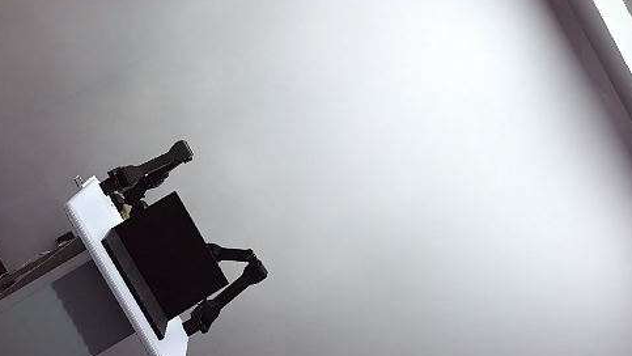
1. Roughly how far is the black box at [151, 267] from the spot at pixel [173, 308] in the actual scene? Reply in plain English.
About 0.16 m, straight-line.
2. Looking at this photo, what's the depth of the spot at pixel [466, 100]? Reply in plain English.
It's roughly 5.40 m from the lens.
3. Please tell me the depth of the black box at [151, 267] as seen from the camera. Reply in plain English.
Around 4.11 m.
4. The spot at pixel [285, 279]: more than 3 m from the lens or not? Reply YES or NO.
YES
5. Range to the spot at pixel [398, 166]? Reply in plain English.
I'd estimate 5.40 m.
